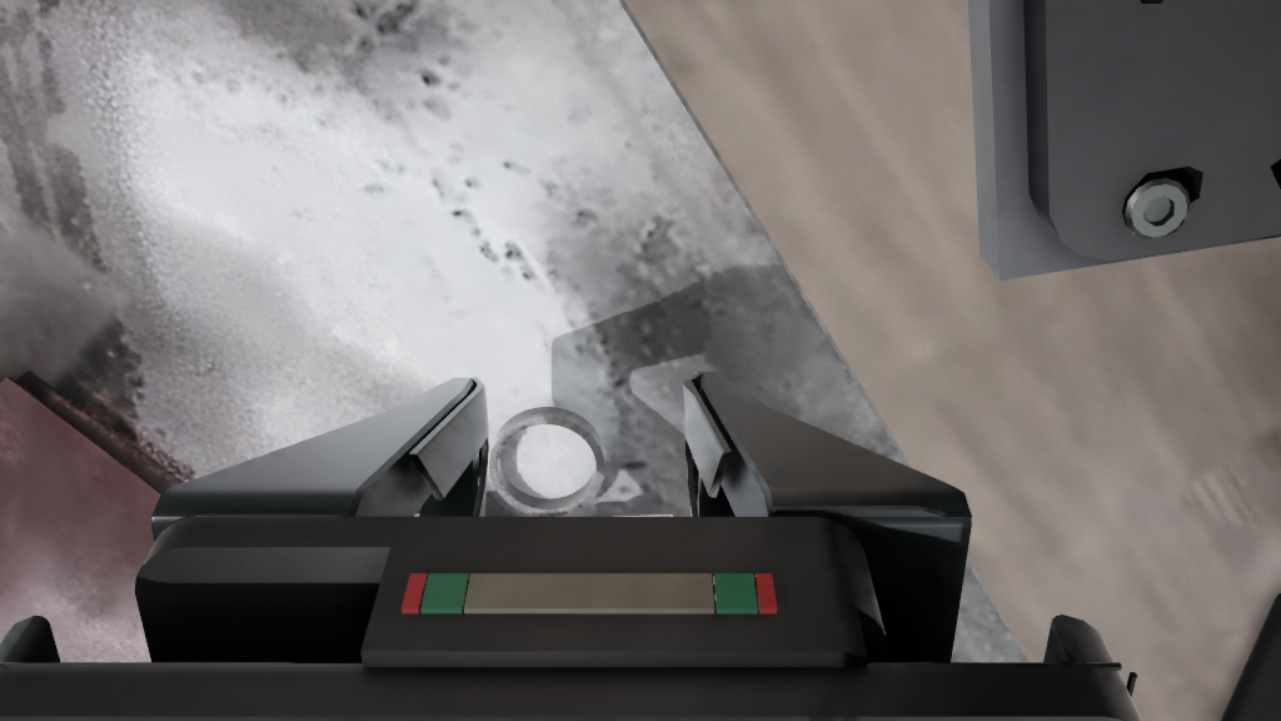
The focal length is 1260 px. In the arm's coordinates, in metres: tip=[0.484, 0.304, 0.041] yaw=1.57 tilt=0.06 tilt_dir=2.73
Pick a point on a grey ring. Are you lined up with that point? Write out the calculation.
Grey ring: pixel (519, 424)
Where the gripper would land: (593, 359)
Offset right in the image ≈ -0.013 m
Offset up in the image ≈ -0.011 m
Image right, in the arm's axes = (cos(yaw), sin(yaw)) = (cos(1.57), sin(1.57)) = (0.001, 1.000)
Image up, in the arm's axes = (-sin(yaw), cos(yaw)) = (-1.000, 0.001)
Move = offset right × image right + offset up × image up = -0.013 × (0.001, 1.000) + (-0.011) × (-1.000, 0.001) = (0.011, -0.013) m
Target = tip + move = (0.484, 0.304) + (0.011, -0.013) = (0.495, 0.291) m
Length of the move = √(0.011² + (-0.013)²) = 0.017 m
Lined up (within 0.02 m)? 0.017 < 0.02, so yes
